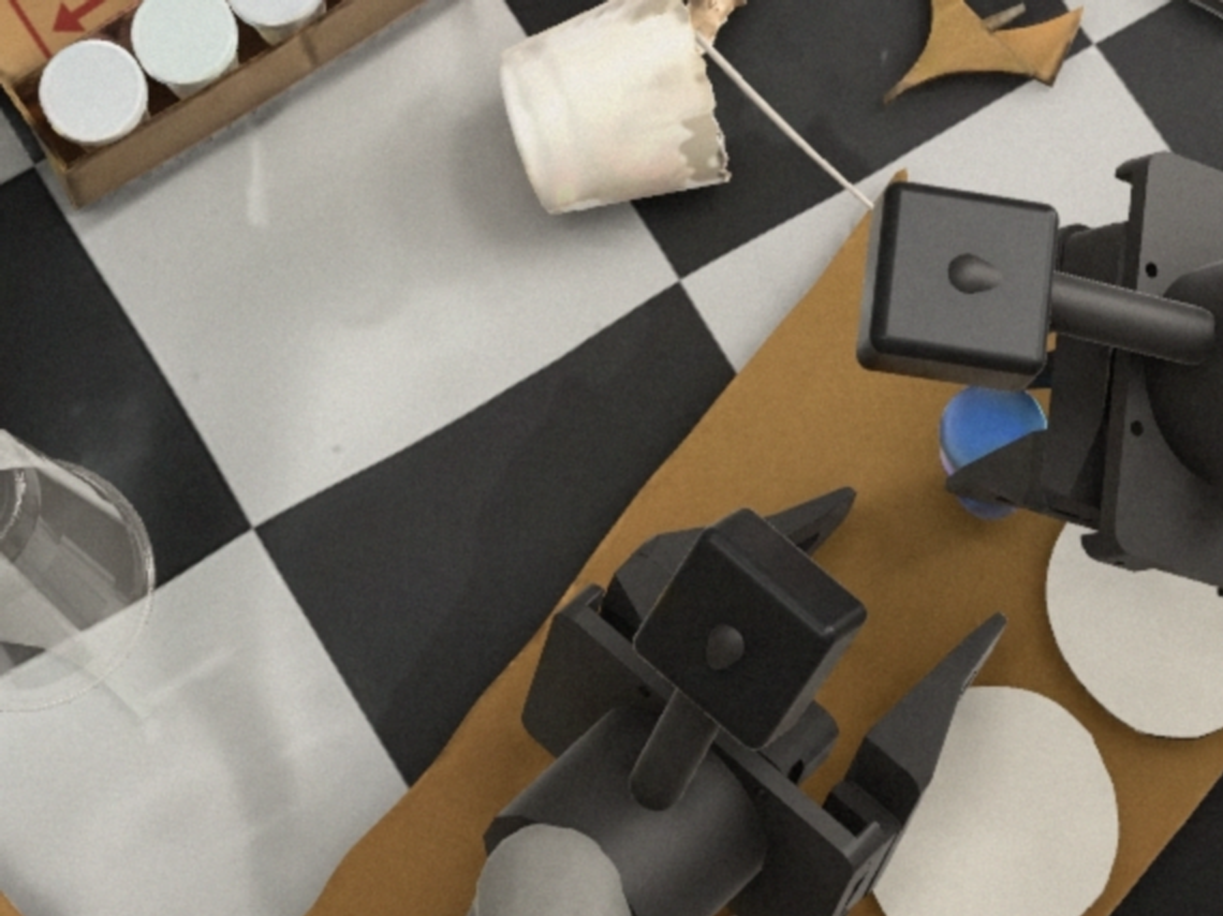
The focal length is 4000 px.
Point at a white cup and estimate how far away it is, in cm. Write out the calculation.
Location: (578, 101)
Endpoints: (684, 6), (687, 188)
Span in the image = √((687 - 684)² + (188 - 6)²) = 182 px
True span ≈ 5.3 cm
Depth = focal length × true span / span in the image = 4000 × 5.3 / 182 = 116.5 cm
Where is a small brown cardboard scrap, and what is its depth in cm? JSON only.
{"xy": [973, 48], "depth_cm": 113.8}
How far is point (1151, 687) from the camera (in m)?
1.094
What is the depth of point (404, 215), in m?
1.141
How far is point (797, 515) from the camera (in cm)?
106.5
